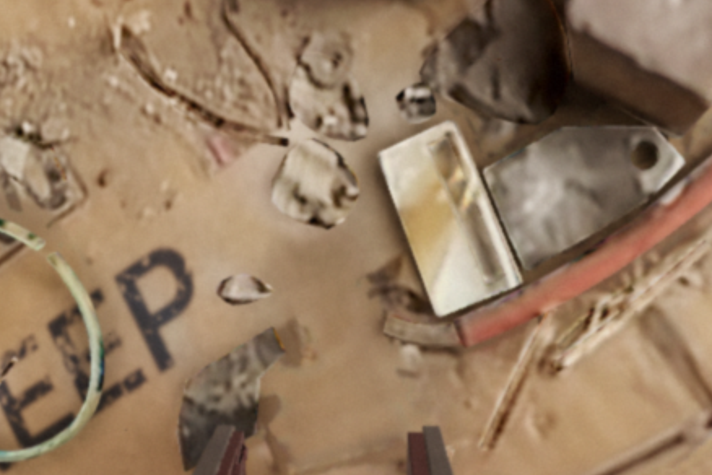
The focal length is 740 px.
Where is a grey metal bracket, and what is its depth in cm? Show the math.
Position in the image: (582, 161)
Endpoints: (502, 222), (659, 132)
Apparent size = √((659 - 502)² + (222 - 132)²) = 181 px
Real size ≈ 4.0 cm
Depth = focal length · real size / apparent size = 740 · 4.0 / 181 = 16.4 cm
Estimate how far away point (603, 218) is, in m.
0.172
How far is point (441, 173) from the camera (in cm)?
18.5
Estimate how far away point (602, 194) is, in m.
0.172
